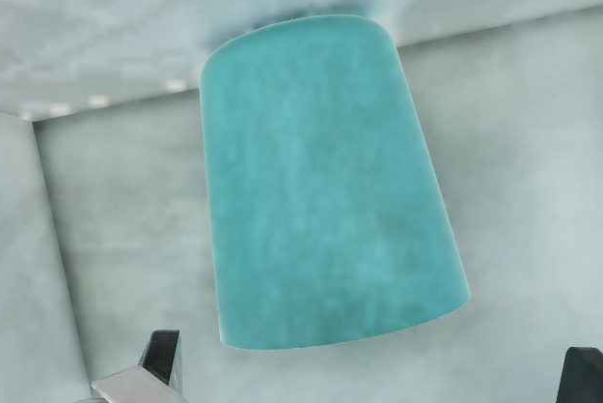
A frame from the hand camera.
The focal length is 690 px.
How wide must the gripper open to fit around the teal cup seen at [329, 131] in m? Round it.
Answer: ~0.06m
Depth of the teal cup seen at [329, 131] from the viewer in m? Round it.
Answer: ~0.17m
